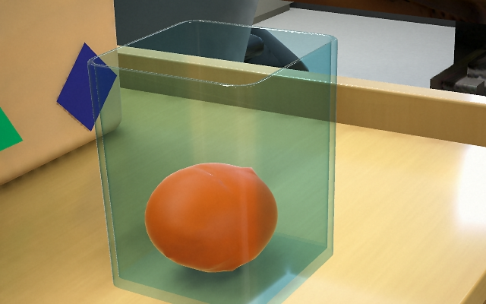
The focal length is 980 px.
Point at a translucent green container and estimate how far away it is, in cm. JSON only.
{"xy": [226, 232], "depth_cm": 28.6}
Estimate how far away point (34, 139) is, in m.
0.407
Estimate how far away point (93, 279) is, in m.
0.326
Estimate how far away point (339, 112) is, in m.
0.457
